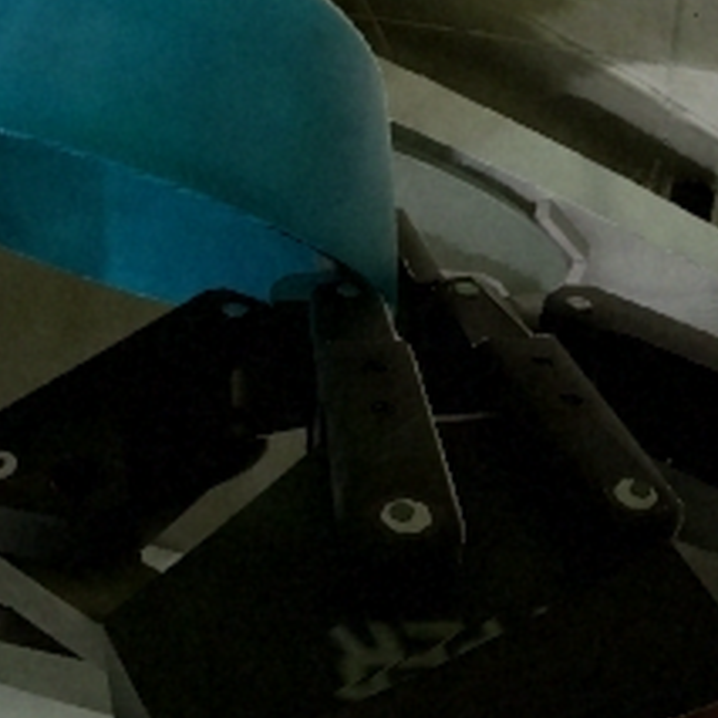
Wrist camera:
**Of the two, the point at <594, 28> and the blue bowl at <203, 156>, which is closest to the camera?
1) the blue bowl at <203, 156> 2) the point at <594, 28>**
1

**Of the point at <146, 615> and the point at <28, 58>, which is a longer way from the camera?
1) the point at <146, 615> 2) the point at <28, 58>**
2

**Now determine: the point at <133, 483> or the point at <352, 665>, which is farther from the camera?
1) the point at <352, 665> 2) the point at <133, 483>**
2

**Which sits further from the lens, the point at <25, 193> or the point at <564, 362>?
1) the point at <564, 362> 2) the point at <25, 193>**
2

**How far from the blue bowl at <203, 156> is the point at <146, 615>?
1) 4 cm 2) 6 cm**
2

